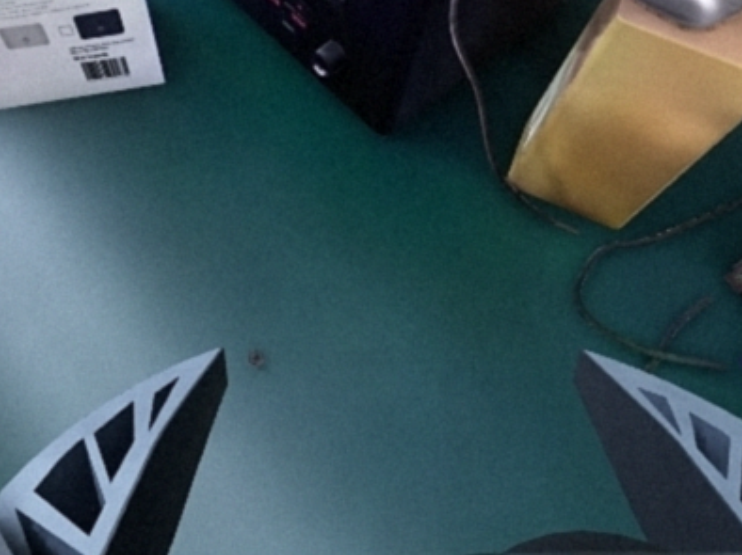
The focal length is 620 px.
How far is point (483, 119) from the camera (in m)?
0.333
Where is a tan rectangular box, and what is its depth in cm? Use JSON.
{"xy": [594, 147], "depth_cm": 34.5}
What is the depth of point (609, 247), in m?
0.389
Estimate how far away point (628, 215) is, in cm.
38.2
